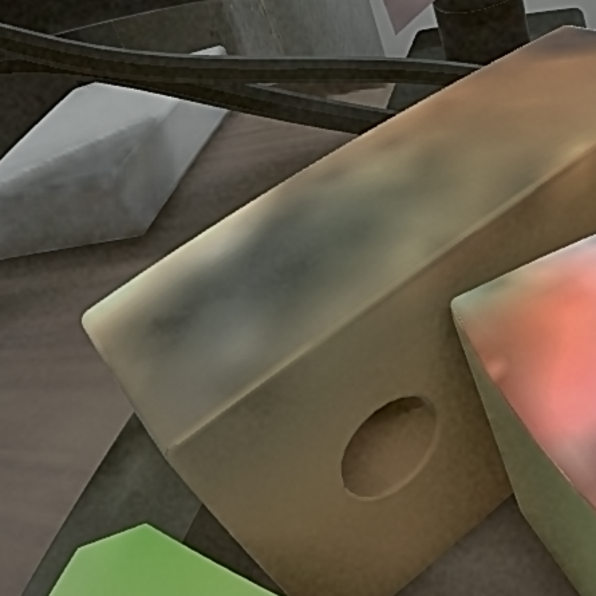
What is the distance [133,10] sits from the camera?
0.230 meters

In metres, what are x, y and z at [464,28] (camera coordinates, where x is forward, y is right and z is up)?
(0.232, 0.058, 0.099)

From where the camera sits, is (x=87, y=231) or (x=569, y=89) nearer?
(x=569, y=89)

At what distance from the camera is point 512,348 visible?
0.076 meters

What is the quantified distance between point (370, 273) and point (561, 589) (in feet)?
0.221

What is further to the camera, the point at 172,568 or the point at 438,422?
the point at 438,422

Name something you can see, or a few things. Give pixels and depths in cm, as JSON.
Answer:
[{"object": "light grey block", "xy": [95, 158], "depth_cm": 25.8}]

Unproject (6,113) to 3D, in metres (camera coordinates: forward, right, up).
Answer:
(0.690, -0.325, 0.198)

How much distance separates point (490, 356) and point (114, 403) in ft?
0.454

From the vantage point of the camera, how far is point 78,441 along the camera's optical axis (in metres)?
0.184

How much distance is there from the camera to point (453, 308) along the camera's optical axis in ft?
0.281

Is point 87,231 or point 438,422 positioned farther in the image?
point 87,231

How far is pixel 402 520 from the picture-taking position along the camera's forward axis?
107mm

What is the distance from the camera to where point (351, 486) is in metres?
0.101

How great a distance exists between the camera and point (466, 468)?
11.1 cm

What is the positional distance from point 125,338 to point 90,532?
49 mm

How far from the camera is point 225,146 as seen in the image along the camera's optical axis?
299 millimetres

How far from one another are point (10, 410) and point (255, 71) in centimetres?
13.6
